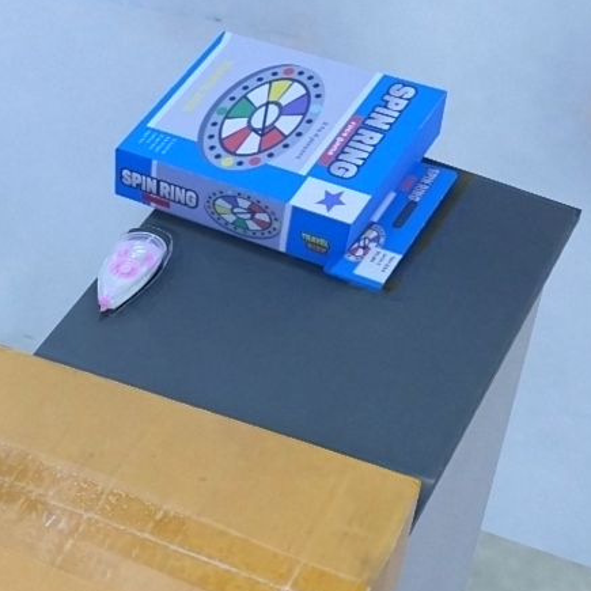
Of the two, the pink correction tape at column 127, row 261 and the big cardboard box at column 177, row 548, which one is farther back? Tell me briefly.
The pink correction tape lies farther out.
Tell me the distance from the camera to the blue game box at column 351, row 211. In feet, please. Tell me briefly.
Depth: 4.2 feet.
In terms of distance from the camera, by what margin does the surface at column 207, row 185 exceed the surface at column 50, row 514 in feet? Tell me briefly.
About 1.0 feet.
